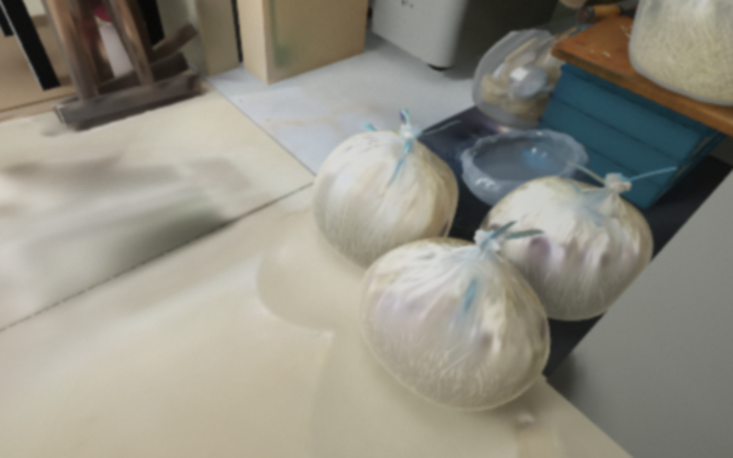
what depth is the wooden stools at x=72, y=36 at Roughly 90.4 cm.
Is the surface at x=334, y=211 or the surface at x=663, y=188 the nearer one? The surface at x=334, y=211.
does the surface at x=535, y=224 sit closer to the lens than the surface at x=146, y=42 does Yes.
